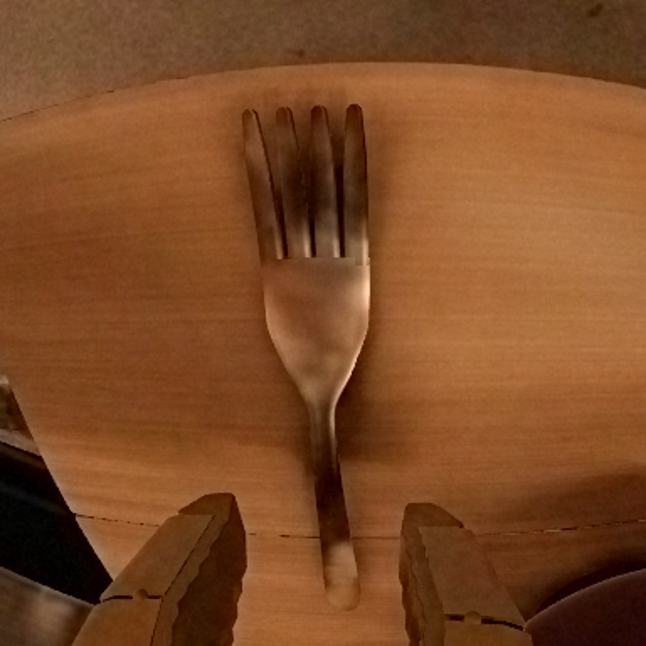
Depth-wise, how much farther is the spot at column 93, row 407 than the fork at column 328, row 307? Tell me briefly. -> 27 mm, approximately.
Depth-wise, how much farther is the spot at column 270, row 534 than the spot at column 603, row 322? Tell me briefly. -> 49 mm, approximately.
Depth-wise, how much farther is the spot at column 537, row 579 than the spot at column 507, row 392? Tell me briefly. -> 40 mm, approximately.
